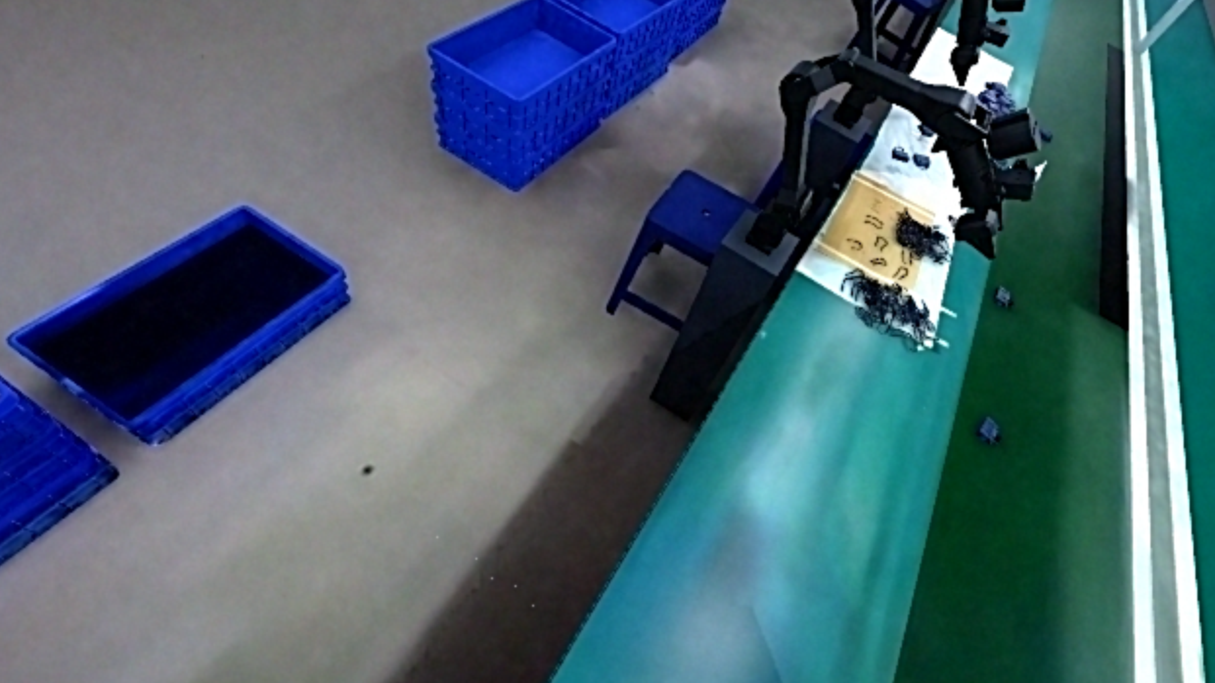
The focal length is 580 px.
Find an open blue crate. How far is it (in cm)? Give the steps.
Location: (231, 333)
Edges: (141, 260), (237, 387)
Span in the image = sqrt((237 - 141)^2 + (387 - 260)^2) = 159 px
Physical span ≈ 40.9 cm
Distance = focal length * physical span / span in the image = 580 * 40.9 / 159 = 149.2 cm
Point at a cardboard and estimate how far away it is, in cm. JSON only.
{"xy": [840, 224], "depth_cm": 137.2}
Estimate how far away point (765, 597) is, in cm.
83.6
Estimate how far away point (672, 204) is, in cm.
168.5
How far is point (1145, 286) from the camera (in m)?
1.559
